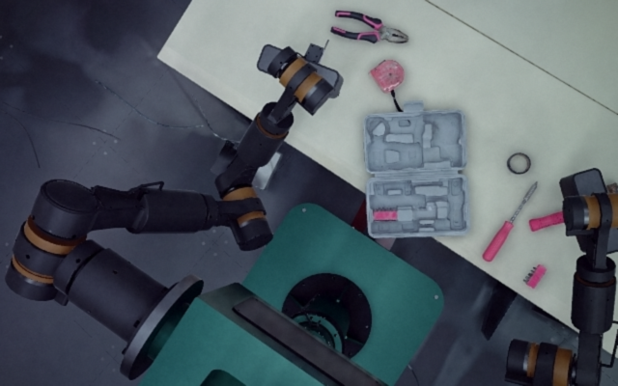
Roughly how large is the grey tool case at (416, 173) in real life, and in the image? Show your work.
Real span ≈ 26.7 cm
Opposite edges: (413, 100), (419, 237)
Span in pixels = sqrt((419 - 413)^2 + (237 - 100)^2) = 137 px
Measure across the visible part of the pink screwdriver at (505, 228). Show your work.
Real span ≈ 17.6 cm
Opposite edges: (485, 260), (535, 185)
Span in pixels = sqrt((535 - 485)^2 + (260 - 185)^2) = 90 px
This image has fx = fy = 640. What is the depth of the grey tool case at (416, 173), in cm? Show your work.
Distance = focal length * real span / span in pixels = 640 * 26.7 / 137 = 124.7 cm
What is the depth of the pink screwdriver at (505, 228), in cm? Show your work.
Distance = focal length * real span / span in pixels = 640 * 17.6 / 90 = 125.2 cm
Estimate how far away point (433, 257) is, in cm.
199.8
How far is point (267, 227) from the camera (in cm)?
115.3
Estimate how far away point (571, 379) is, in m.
1.061
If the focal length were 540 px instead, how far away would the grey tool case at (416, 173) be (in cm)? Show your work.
Distance = focal length * real span / span in pixels = 540 * 26.7 / 137 = 105.2 cm
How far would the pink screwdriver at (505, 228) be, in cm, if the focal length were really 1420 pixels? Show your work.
Distance = focal length * real span / span in pixels = 1420 * 17.6 / 90 = 277.7 cm
